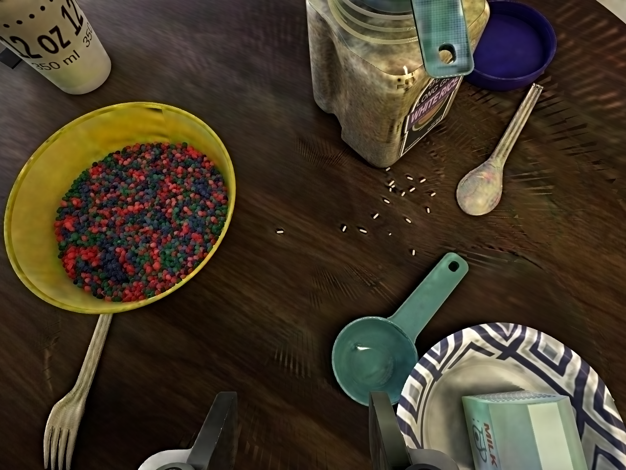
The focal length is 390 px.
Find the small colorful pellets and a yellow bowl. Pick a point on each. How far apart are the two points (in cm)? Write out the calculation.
Small colorful pellets: at (111, 225), depth ≈ 31.8 cm
Yellow bowl: at (80, 150), depth ≈ 33.5 cm
Difference across the image ≈ 7.4 cm
Depth difference = 33.5 - 31.8 = 1.7 cm
Straight-line distance = √(difference across the image² + depth difference²) = √(7.4² + 1.7²) = 7.6 cm
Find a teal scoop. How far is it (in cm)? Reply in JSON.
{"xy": [383, 363], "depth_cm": 30.8}
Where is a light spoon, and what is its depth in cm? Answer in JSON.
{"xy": [484, 180], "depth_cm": 34.1}
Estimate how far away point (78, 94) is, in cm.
41.1
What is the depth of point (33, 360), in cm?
32.8
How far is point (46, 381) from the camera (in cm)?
32.2
